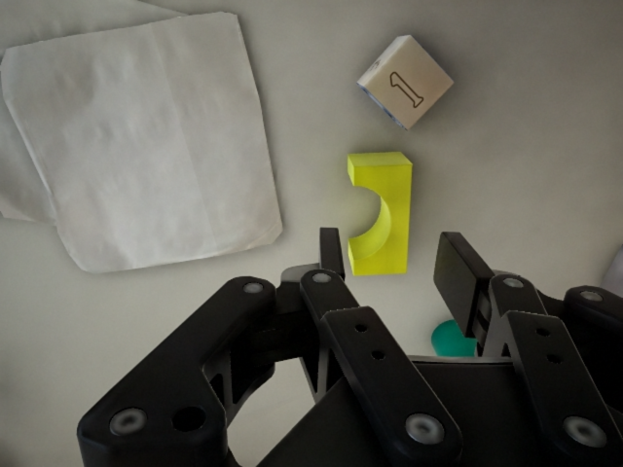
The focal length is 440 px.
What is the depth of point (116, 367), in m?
0.294
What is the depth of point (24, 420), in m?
0.310
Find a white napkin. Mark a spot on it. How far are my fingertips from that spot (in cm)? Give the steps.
Where the fingertips would meet: pixel (385, 254), depth ≈ 16.9 cm
White napkin: pixel (131, 184), depth ≈ 24.0 cm
Ahead = object depth - fingertip depth = 24.0 - 16.9 = 7.1 cm
Right of the fingertips ≈ -12.6 cm
Down from the fingertips ≈ -3.5 cm
Straight-line distance = sqrt(ahead^2 + right^2 + down^2) = sqrt(7.1^2 + (-12.6)^2 + (-3.5)^2) = 14.9 cm
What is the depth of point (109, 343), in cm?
28.6
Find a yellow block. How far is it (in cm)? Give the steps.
Location: (393, 233)
Opposite edges: (379, 152), (381, 274)
Size in pixels = sqrt((381 - 379)^2 + (274 - 152)^2) = 122 px
Real size ≈ 6.5 cm
Depth = focal length * real size / size in pixels = 440 * 6.5 / 122 = 23.4 cm
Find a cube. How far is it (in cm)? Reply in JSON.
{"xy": [402, 94], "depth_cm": 20.2}
